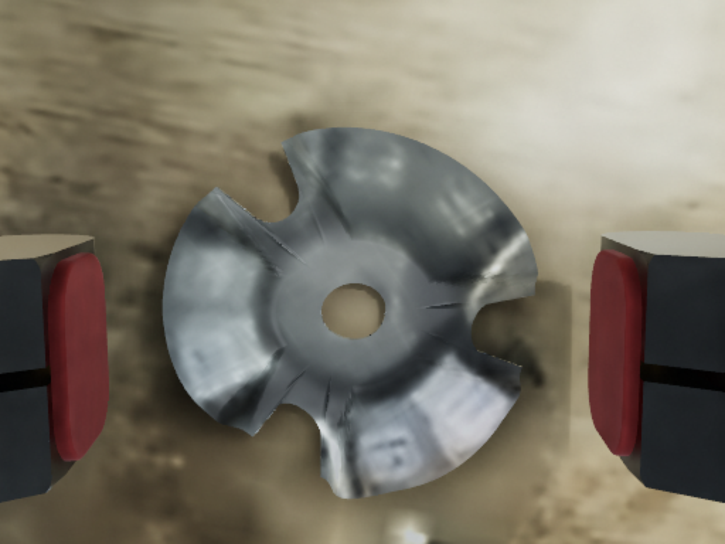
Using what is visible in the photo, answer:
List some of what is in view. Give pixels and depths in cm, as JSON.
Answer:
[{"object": "shiny ramp plate", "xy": [431, 378], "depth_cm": 19.7}]

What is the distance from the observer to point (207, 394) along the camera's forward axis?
190mm

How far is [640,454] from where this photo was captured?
13.4 cm

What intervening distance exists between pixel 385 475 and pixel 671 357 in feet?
0.274

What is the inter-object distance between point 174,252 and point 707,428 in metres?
0.114

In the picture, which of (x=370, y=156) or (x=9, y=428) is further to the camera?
(x=370, y=156)

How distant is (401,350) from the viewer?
0.650 ft

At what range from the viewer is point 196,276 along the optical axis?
188mm

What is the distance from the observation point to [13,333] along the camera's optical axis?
5.04 inches

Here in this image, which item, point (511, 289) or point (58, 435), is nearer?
point (58, 435)

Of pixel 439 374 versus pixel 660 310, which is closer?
pixel 660 310

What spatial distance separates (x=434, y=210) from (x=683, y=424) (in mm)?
78

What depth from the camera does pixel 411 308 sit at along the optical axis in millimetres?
197

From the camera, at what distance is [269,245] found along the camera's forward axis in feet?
0.636

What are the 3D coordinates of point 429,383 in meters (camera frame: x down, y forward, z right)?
(0.026, 0.197, 0.016)

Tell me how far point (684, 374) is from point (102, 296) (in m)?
0.105

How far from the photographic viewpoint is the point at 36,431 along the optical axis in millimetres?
131

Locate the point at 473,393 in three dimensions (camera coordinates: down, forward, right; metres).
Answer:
(0.028, 0.193, 0.026)
